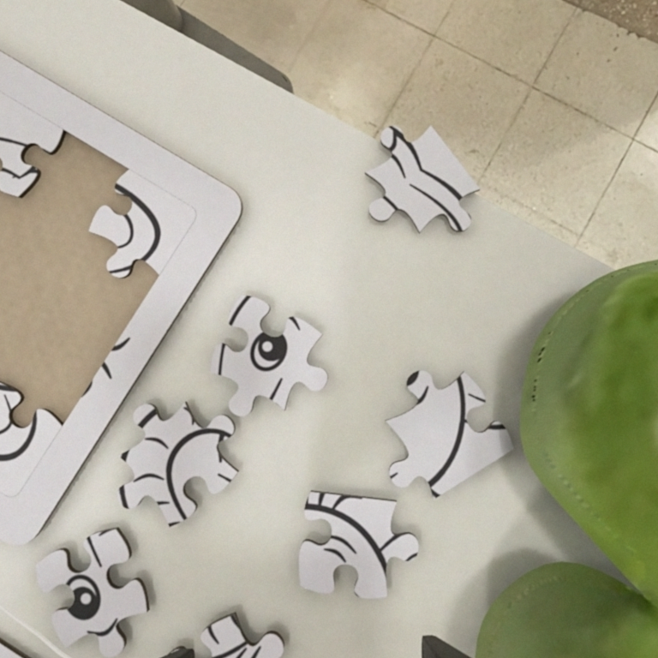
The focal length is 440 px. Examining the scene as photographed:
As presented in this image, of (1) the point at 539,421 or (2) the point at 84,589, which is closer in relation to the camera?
(1) the point at 539,421

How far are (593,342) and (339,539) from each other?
3.59 inches

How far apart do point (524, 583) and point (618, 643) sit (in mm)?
25

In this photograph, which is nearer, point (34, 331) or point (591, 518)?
point (591, 518)

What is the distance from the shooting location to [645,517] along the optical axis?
0.101 meters

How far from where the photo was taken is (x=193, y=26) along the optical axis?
0.907 metres

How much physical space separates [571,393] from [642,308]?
0.027 m

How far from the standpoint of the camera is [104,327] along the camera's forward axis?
5.77 inches

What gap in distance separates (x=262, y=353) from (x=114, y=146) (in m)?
0.084

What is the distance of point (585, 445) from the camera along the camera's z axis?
104 millimetres

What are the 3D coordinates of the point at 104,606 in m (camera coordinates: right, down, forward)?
(-0.067, 0.084, 0.140)

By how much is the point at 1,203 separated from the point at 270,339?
10.1cm

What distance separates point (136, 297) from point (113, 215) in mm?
28

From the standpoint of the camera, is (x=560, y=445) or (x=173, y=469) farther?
(x=173, y=469)

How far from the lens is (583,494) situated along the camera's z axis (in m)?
0.109

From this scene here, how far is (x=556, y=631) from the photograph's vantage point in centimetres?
9.5

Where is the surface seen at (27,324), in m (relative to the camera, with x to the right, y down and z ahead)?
(-0.096, -0.002, 0.149)

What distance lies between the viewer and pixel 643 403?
9.1cm

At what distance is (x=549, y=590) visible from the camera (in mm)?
107

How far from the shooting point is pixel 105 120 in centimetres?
14.9

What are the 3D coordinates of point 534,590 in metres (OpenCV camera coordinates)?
(0.052, 0.066, 0.109)
